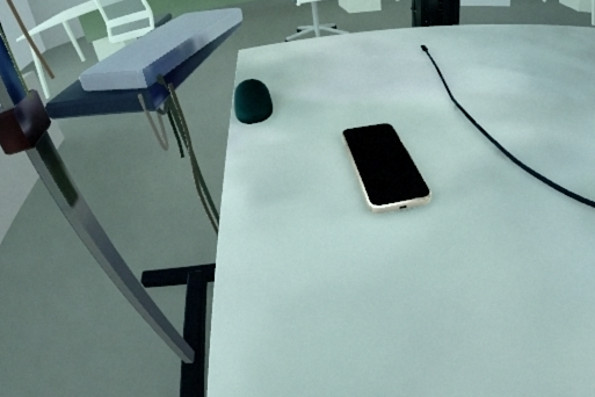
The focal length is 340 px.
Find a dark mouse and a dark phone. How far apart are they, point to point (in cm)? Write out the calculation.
Dark mouse: at (245, 100), depth ≈ 53.3 cm
Dark phone: at (374, 151), depth ≈ 40.9 cm
Difference across the image ≈ 18.6 cm
Depth difference = 53.3 - 40.9 = 12.4 cm
Straight-line distance = √(difference across the image² + depth difference²) = √(18.6² + 12.4²) = 22.4 cm
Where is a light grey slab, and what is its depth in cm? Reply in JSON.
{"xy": [188, 27], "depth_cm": 50.8}
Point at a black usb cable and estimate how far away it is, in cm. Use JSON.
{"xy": [517, 161], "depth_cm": 35.5}
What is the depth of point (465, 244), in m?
0.293
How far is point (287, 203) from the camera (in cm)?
38.2
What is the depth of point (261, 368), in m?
0.240
